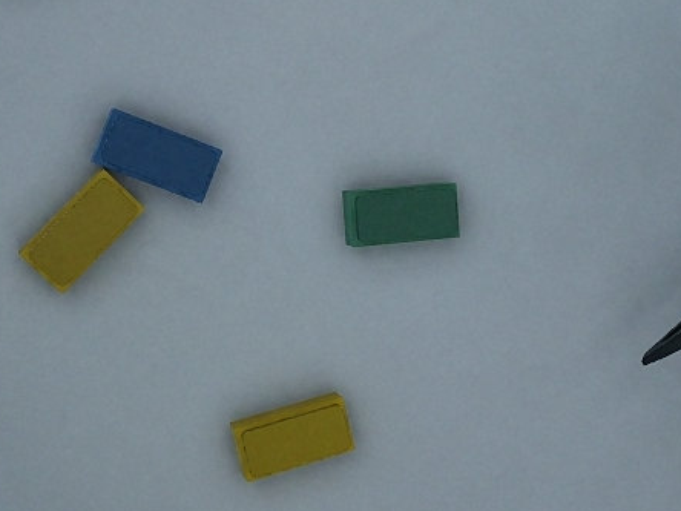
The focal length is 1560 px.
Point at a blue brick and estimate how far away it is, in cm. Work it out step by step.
Location: (137, 157)
Edge pixels: (101, 134), (213, 177)
Apparent span = √((213 - 101)² + (177 - 134)²) = 120 px
True span ≈ 6.4 cm
Distance from the camera = focal length × true span / apparent span = 1560 × 6.4 / 120 = 83.2 cm
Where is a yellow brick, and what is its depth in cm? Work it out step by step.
Location: (80, 249)
Edge pixels: (39, 273), (123, 189)
Apparent span = √((123 - 39)² + (273 - 189)²) = 119 px
True span ≈ 6.3 cm
Distance from the camera = focal length × true span / apparent span = 1560 × 6.3 / 119 = 82.6 cm
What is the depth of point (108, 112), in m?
0.866
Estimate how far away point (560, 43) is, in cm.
94.2
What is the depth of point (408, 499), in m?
0.922
